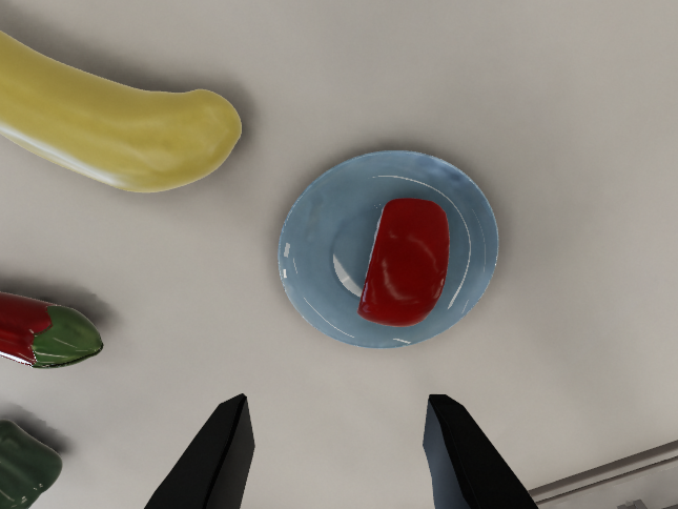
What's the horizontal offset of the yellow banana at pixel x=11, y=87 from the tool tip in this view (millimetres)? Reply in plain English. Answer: To line the gripper up with the yellow banana at pixel x=11, y=87, it needs to move 91 millimetres left.
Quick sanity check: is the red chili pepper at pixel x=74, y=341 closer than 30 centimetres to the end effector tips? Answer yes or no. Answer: yes
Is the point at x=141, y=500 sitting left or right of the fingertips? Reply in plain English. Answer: The side of the gripper that the point at x=141, y=500 is on is the left.
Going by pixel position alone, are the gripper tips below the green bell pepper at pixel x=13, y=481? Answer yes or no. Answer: No.
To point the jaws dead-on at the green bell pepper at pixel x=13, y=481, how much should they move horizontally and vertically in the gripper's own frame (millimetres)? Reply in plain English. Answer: In the tool frame, pointing the fingers straight at the green bell pepper at pixel x=13, y=481 calls for a shift of 185 millimetres left and 96 millimetres down.
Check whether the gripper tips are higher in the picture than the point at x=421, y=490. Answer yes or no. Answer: Yes.
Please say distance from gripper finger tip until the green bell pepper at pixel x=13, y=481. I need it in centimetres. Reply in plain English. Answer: The distance separating the green bell pepper at pixel x=13, y=481 from the fingertips is 21.2 centimetres.
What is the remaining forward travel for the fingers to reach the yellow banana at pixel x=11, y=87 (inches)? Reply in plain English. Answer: Looking down the gripper's axis, the fingertips are behind the yellow banana at pixel x=11, y=87 by 1.1 inches.
